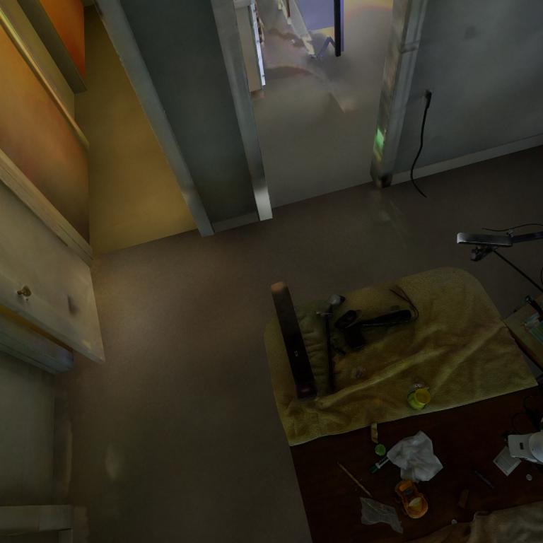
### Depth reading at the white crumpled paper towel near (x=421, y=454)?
About 1.54 m.

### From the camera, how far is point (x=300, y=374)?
About 1.68 m.

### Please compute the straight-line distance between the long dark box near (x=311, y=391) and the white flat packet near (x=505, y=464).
About 0.75 m.

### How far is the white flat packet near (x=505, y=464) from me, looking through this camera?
About 1.49 m.

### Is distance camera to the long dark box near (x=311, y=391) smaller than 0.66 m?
No.

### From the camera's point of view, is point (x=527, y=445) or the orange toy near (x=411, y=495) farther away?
The orange toy near (x=411, y=495).

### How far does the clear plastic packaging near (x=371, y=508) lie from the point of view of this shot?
About 1.48 m.

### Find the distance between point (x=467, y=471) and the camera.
About 1.50 m.

